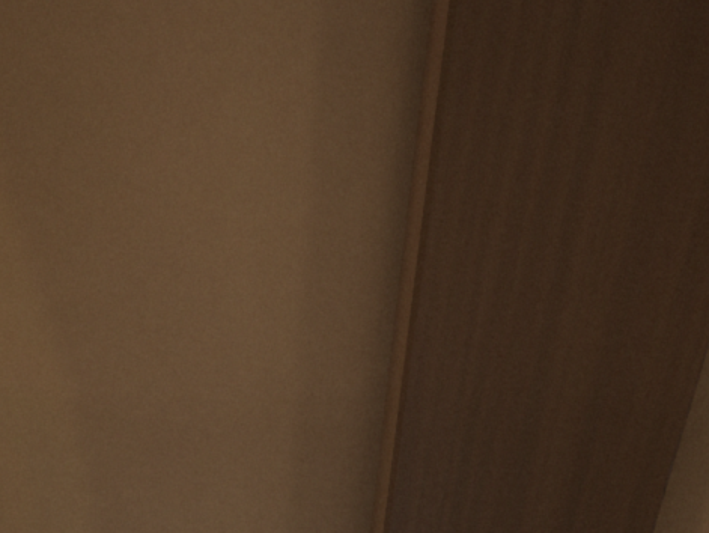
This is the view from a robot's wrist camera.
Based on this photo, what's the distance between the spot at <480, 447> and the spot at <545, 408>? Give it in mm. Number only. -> 13
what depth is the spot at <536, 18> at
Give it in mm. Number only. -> 149
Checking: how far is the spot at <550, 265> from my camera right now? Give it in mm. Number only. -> 168
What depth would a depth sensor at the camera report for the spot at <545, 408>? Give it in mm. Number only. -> 182
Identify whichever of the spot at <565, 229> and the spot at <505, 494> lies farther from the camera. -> spot at <505, 494>
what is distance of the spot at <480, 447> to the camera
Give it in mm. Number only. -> 185
